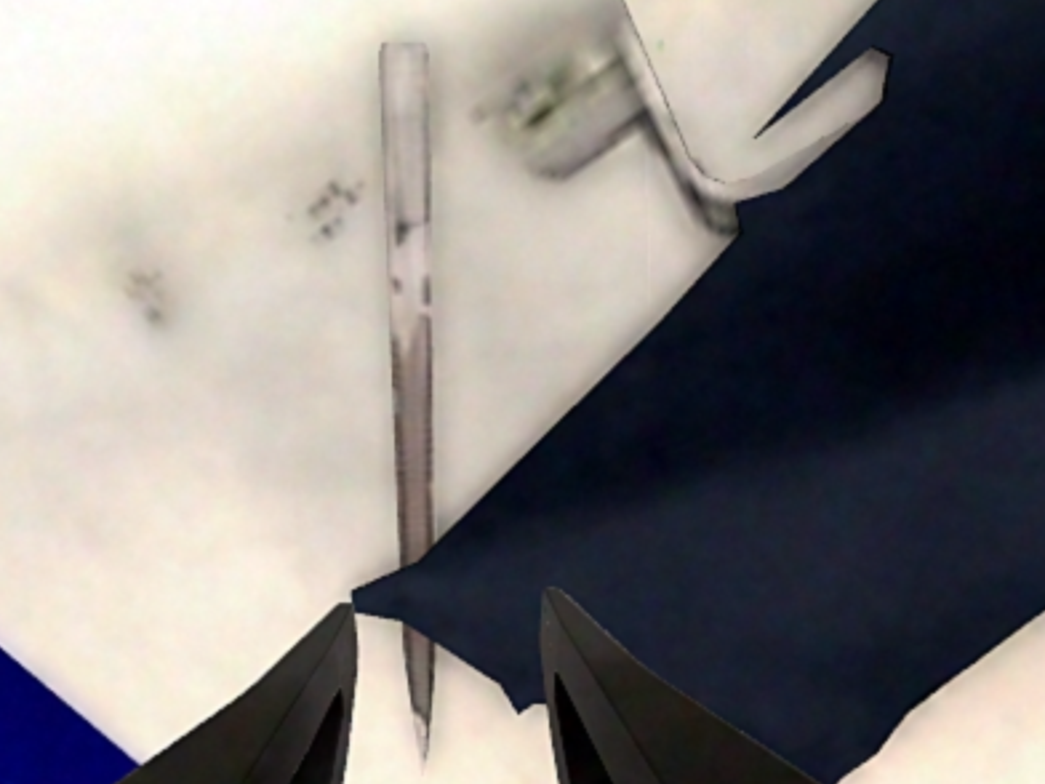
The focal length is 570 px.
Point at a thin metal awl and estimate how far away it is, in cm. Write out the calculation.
Location: (406, 316)
Edge pixels: (403, 42), (416, 562)
Span in the image = sqrt((416 - 403)^2 + (562 - 42)^2) = 520 px
True span ≈ 14.0 cm
Depth = focal length * true span / span in the image = 570 * 14.0 / 520 = 15.3 cm
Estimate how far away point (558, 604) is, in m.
0.096
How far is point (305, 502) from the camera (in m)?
0.173
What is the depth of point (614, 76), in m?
0.134
